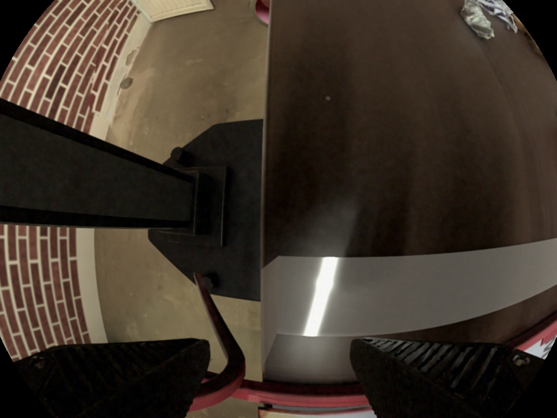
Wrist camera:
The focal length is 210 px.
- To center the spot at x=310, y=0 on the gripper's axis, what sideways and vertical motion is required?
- That's 3.0 centimeters right and 25.7 centimeters up.
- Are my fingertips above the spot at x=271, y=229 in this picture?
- No.
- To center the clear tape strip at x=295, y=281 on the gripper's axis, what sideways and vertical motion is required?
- That's 0.8 centimeters right and 1.9 centimeters up.
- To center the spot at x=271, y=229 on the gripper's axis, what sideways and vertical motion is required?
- That's 0.5 centimeters left and 4.8 centimeters up.
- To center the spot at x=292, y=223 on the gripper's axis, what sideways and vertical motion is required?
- That's 0.7 centimeters right and 5.1 centimeters up.
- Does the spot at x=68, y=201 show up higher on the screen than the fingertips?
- Yes.
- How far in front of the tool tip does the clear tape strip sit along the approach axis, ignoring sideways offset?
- The clear tape strip: 4.1 centimeters.
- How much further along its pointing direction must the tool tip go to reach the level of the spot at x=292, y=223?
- Close to 4.2 centimeters.
